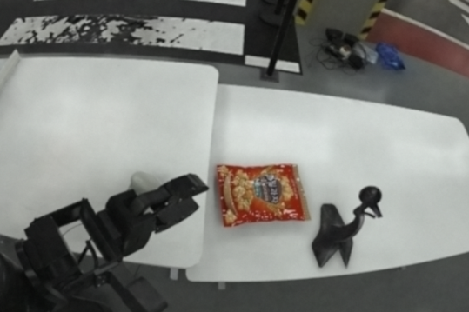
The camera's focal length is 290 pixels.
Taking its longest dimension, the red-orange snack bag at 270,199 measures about 21.3 centimeters.
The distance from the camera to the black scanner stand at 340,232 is 65.8 centimeters.
